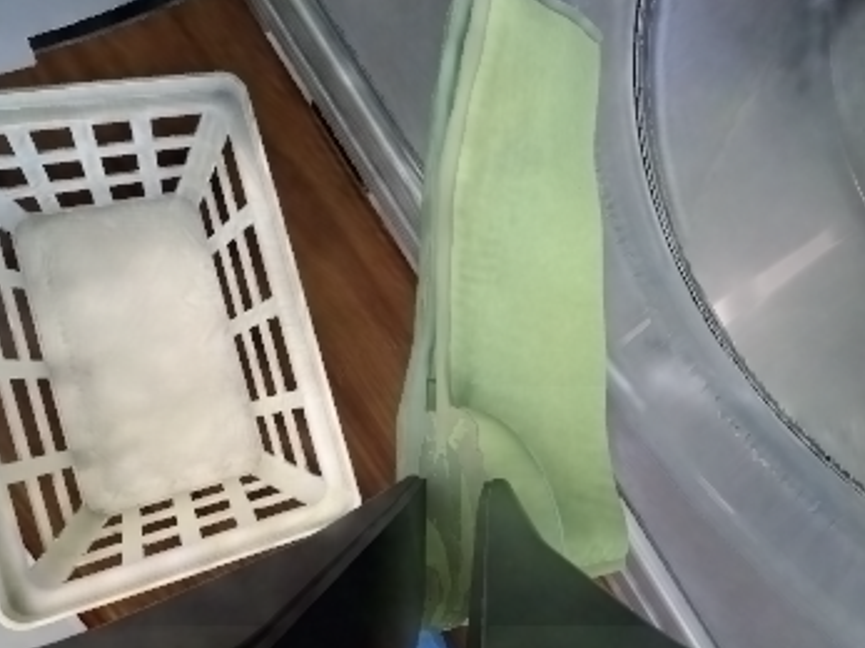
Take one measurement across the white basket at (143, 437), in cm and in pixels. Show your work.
True span: about 15.1 cm
Opposite edges: (48, 84), (183, 577)
Span in pixels = sqrt((183 - 48)^2 + (577 - 84)^2) = 511 px
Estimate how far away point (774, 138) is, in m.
0.267
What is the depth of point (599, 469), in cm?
12.9
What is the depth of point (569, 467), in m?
0.127
